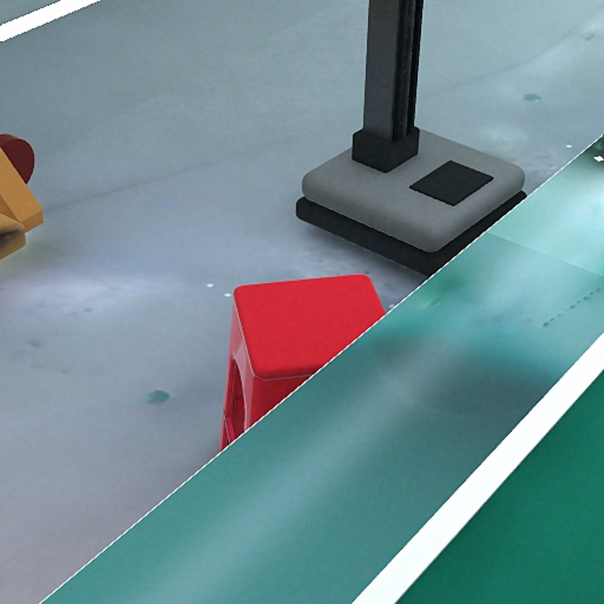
the point at [375, 172] camera range	3.45 metres
the point at [1, 198] → the point at [518, 477] length	2.12 metres
more distant: the point at [518, 477] or the point at [372, 25]	the point at [372, 25]
nearest pick (the point at [425, 332], the point at [253, 405])	the point at [425, 332]
range to the point at [254, 514]	1.64 metres
